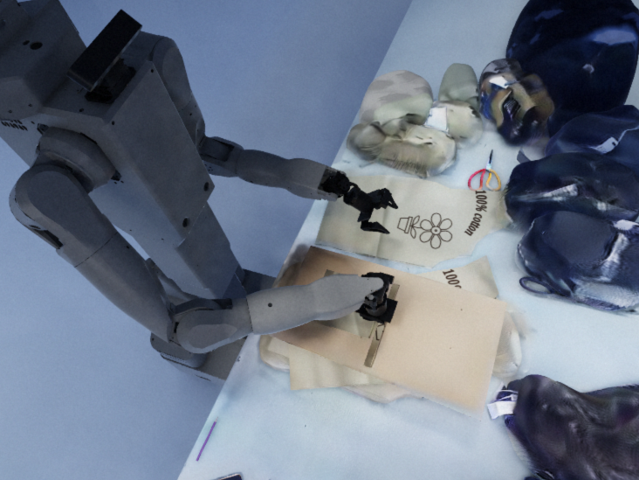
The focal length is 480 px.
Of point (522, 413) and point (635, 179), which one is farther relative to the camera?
point (635, 179)

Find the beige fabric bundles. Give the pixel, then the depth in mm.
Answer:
[411, 139], 1676 mm

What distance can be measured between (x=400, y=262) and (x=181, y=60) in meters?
0.88

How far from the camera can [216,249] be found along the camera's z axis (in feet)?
5.08

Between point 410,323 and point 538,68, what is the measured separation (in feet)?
3.62

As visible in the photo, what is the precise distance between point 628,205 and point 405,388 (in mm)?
856

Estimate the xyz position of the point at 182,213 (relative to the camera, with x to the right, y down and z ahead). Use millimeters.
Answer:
(-345, -66, 1213)

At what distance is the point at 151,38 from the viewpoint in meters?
1.13

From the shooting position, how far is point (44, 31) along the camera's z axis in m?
0.94

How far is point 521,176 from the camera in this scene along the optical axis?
157.0cm

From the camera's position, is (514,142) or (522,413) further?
(514,142)

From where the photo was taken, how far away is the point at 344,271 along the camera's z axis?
1486 millimetres

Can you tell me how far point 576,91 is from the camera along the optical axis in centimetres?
160.6

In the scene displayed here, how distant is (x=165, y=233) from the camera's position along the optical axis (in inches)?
49.50

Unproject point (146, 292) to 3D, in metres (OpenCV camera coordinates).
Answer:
(-0.371, 0.112, 1.029)

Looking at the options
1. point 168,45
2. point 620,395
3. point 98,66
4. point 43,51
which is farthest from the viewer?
point 620,395

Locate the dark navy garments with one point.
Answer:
(511, 52)

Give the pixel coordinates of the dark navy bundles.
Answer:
[563,258]

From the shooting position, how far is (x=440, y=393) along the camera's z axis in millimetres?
1262

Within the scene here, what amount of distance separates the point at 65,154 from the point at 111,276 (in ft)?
0.86
